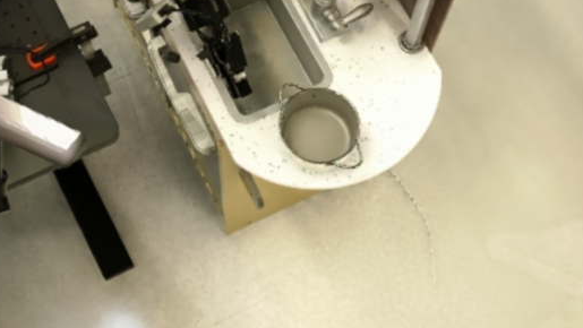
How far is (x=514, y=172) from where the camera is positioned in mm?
2199

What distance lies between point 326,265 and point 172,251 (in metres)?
0.333

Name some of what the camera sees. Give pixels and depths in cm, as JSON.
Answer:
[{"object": "tap lever", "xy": [358, 14], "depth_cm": 161.2}, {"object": "silver pot", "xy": [307, 136], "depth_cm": 159.6}]

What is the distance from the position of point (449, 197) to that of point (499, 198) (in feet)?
0.368

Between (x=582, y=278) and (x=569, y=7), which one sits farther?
(x=569, y=7)

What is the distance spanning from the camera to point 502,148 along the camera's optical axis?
2217 millimetres

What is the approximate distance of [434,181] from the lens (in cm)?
218.3

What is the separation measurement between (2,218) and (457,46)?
110.8cm

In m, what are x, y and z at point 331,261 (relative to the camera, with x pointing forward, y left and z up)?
(2.110, -0.086, -0.212)

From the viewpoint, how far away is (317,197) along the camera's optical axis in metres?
2.158

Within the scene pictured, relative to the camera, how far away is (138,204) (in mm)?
2134

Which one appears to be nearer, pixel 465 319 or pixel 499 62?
pixel 465 319

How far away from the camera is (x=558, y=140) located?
2.230 meters

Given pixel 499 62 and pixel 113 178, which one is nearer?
pixel 113 178

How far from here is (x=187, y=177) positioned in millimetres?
2160

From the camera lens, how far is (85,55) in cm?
151.3

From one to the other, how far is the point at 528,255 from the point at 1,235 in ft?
3.750

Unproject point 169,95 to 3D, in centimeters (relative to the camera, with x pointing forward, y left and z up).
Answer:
(175.5, 22.0, 12.3)
